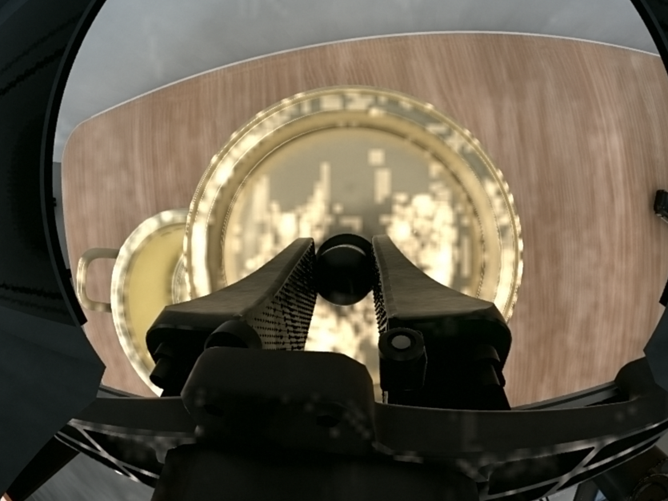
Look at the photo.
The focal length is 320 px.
In this image, the depth of the surface at (264,115) is roughly 0.14 metres.
Seen from the camera, the surface at (239,18) lies at a depth of 0.18 metres.
Between the surface at (173,2) and the black rounded block near (663,198), the object deeper in the scene is the black rounded block near (663,198).
A string stretched from the black rounded block near (663,198) to the surface at (264,115) would measure 0.37 metres.
In camera coordinates, the surface at (587,158) has a depth of 0.22 metres.
Between the surface at (506,280) and the surface at (587,158), the distance is 0.20 metres.
The surface at (439,162) is at a depth of 0.14 metres.
The surface at (618,193) is at a depth of 0.22 metres.
